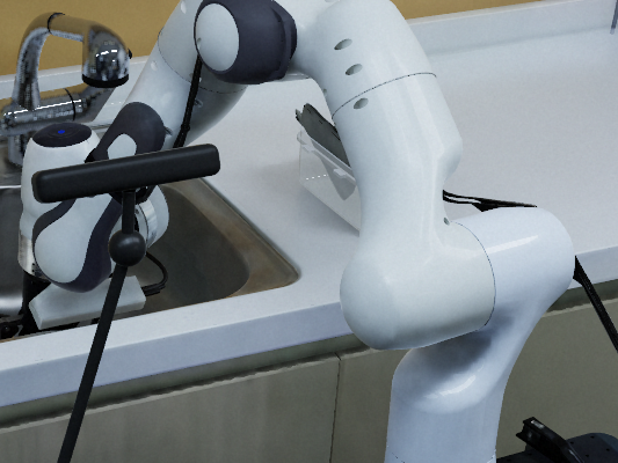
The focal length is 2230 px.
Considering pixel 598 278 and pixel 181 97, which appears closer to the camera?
pixel 181 97

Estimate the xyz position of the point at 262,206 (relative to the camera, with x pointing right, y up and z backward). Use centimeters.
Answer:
(-5.9, 3.2, -282.1)

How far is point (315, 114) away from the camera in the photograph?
2802 millimetres

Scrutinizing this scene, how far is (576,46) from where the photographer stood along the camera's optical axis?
3377 mm

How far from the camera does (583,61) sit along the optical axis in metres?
3.325

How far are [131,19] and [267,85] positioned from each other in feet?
0.774

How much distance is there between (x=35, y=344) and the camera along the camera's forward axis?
2.477 meters

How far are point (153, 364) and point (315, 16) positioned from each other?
516 mm

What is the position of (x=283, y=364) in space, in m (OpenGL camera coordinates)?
(-0.030, -0.158, -2.652)

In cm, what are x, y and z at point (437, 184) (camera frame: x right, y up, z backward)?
(12.3, 4.5, -212.5)

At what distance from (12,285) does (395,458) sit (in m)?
0.863

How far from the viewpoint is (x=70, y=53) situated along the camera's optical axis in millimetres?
3020

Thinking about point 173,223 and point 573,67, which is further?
point 573,67

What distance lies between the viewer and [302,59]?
2211 mm

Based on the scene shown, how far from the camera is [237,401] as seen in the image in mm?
2623

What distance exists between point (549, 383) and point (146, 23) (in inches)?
29.28

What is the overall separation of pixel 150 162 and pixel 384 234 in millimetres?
240

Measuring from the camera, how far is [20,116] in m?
2.854

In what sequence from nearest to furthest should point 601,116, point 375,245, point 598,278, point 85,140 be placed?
point 375,245 < point 85,140 < point 598,278 < point 601,116

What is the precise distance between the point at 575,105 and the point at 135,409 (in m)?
0.932

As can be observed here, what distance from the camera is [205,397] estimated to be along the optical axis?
8.523 feet

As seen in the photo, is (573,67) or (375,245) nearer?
(375,245)

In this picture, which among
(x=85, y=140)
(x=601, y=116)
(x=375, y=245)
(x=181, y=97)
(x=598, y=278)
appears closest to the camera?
(x=375, y=245)
